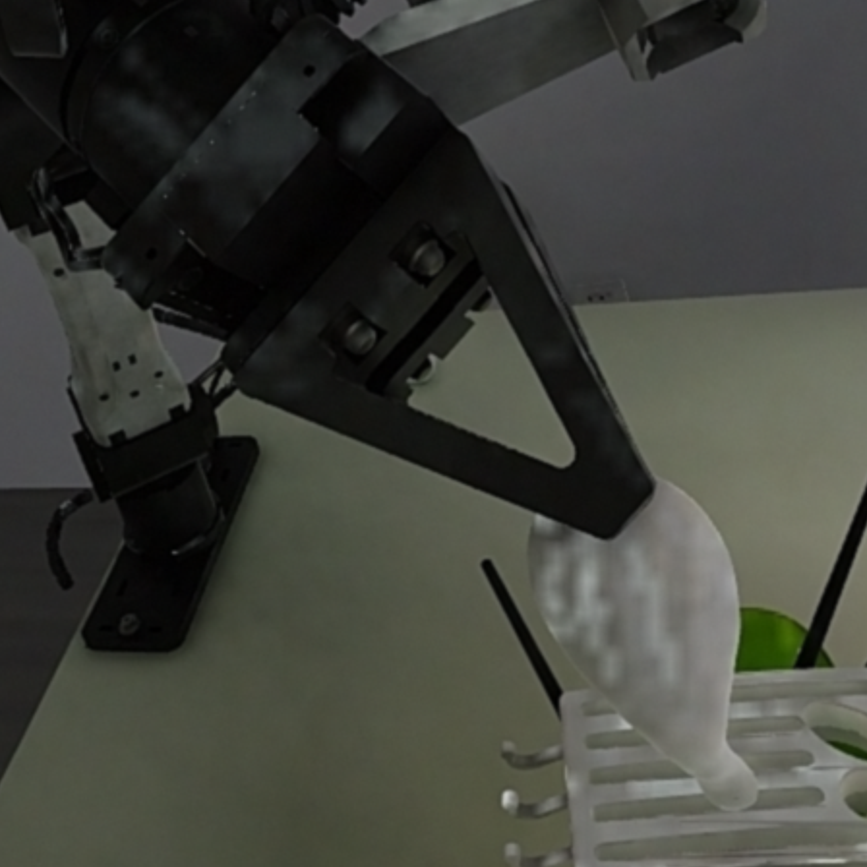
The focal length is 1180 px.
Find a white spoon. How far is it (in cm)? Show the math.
Pixel: (649, 614)
Edge pixels: (586, 681), (738, 627)
Span in the image = √((738 − 586)² + (681 − 627)²) = 161 px
Actual span ≈ 3.3 cm
Depth = focal length × actual span ÷ span in the image = 1180 × 3.3 ÷ 161 = 24.2 cm
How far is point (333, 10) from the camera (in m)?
0.242
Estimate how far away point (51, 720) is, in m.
0.727
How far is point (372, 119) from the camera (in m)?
0.218
